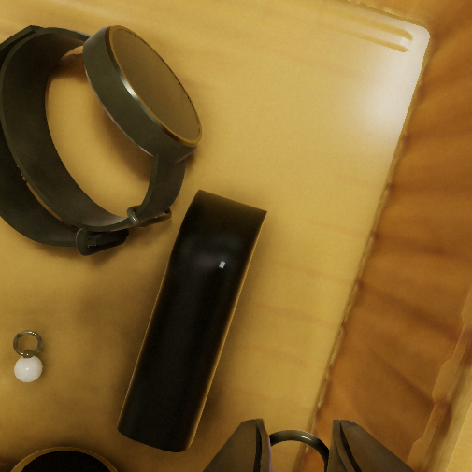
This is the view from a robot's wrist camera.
- For a 1.1 centimeters opening, is the black curved bar at [191, 347] narrow enough?
= no
- distance the dark wristwatch at [5, 120] and the black curved bar at [191, 347]
[centimeters] Round it. Digits only.
= 8
- What would the black curved bar at [191, 347] measure tip to tip? [centimeters] Round it. Digits only.
= 7
